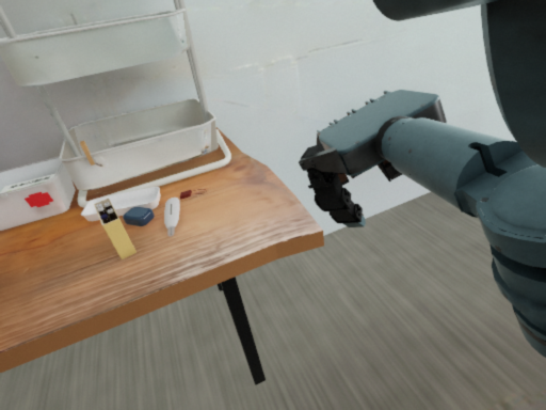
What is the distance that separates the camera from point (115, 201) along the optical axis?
0.822m

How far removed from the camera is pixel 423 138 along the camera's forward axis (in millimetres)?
224

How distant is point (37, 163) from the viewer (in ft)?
2.882

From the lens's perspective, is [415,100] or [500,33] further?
[415,100]

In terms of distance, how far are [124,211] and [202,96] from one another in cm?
40.3

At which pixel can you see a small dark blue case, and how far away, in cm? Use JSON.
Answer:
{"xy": [141, 215], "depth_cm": 71.9}

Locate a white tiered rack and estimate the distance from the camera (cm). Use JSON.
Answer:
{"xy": [178, 142], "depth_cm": 85.3}

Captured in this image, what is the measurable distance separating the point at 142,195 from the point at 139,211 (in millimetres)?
106

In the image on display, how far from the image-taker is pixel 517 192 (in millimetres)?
155

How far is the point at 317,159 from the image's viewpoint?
307mm

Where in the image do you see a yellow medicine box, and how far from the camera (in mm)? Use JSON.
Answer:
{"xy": [117, 231], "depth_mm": 607}

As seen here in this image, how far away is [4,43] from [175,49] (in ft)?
1.078

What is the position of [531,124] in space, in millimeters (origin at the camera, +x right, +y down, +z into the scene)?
(43, -14, 53)

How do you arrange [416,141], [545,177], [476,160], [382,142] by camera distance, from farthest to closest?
[382,142]
[416,141]
[476,160]
[545,177]

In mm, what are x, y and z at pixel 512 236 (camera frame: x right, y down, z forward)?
(108, 14, 143)

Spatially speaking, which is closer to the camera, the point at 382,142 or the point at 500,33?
the point at 500,33

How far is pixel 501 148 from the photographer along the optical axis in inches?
7.06

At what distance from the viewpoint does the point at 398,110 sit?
311 mm

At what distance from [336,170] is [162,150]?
655 mm

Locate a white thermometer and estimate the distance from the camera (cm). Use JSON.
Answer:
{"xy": [173, 217], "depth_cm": 71.1}

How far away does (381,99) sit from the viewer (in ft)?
1.190
